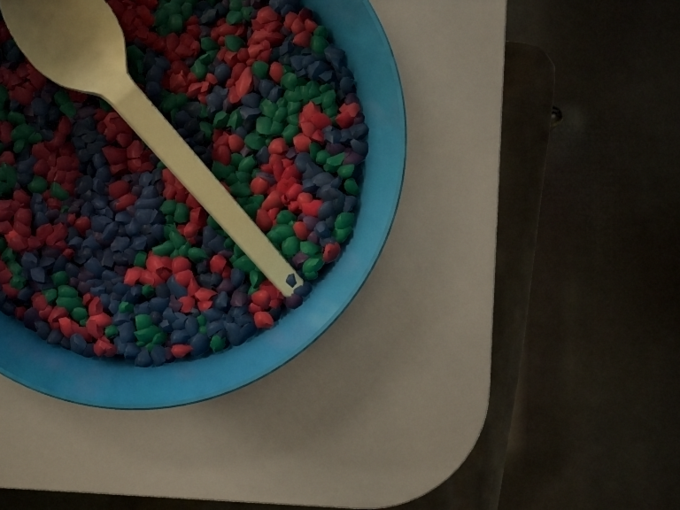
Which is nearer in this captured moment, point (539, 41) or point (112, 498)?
point (112, 498)

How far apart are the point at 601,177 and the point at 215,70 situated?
81.8 centimetres

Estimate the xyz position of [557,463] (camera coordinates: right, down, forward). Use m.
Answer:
(0.165, 0.158, 1.387)

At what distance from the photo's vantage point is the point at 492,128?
25.76 inches

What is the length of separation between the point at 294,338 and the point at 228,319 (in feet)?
0.10

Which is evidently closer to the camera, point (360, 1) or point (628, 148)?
point (360, 1)

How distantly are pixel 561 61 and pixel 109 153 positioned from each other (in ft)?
2.75

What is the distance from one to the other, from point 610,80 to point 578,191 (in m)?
0.09

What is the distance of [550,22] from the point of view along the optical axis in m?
1.41

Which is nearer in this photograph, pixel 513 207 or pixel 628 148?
pixel 513 207

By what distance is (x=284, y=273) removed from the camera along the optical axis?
609mm

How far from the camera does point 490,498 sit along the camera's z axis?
3.183 feet

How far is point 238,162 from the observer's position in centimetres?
61.9

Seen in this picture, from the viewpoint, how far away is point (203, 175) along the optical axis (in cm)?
60.6

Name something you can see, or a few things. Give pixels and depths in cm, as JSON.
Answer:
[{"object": "cream plastic spoon", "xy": [68, 36], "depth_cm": 61.5}]

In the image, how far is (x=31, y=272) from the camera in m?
0.61

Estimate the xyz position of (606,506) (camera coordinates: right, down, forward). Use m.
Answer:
(0.202, 0.191, 1.384)

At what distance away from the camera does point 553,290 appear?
1.40 metres
